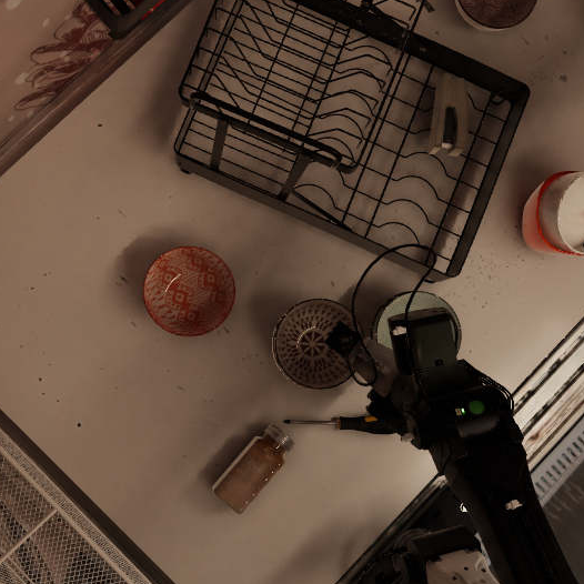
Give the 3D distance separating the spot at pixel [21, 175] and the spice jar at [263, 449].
approx 48.2 centimetres
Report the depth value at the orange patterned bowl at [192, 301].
Roughly 98.4 centimetres from the viewpoint.
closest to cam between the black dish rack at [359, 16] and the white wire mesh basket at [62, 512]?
The white wire mesh basket, I think.
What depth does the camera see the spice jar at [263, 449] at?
Its depth is about 93.6 centimetres.
